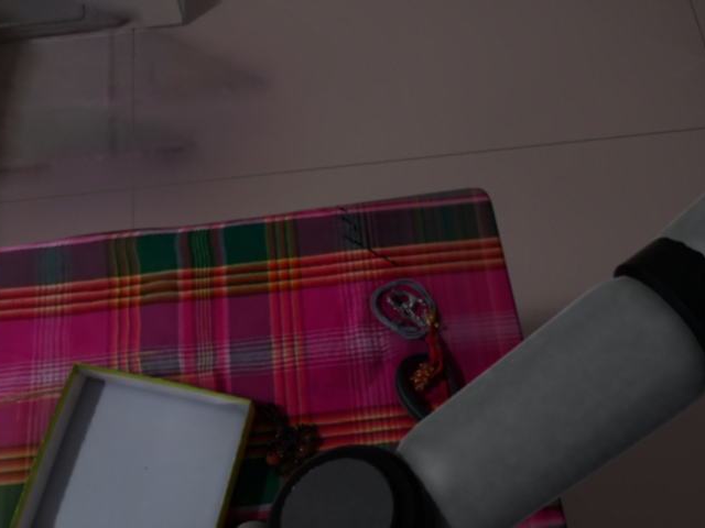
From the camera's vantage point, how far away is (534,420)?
32.1cm

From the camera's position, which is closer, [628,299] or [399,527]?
[399,527]

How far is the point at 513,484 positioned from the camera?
1.047 feet

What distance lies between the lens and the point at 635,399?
1.058ft

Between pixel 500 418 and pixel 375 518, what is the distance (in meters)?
0.060

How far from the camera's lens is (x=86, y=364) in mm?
712

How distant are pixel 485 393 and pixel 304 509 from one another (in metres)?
0.082

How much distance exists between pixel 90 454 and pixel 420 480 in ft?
1.525

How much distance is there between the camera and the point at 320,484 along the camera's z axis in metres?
0.327

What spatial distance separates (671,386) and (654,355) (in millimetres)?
14

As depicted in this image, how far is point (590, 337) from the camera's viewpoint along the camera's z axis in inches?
12.98

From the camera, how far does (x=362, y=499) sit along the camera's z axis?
31.7 centimetres

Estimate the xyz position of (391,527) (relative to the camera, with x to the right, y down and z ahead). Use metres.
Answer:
(0.014, 0.094, 0.307)

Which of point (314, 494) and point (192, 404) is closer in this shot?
point (314, 494)

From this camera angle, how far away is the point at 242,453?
0.705 metres

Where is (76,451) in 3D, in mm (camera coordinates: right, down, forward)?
(-229, 156, 714)

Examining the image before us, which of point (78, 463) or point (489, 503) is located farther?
point (78, 463)
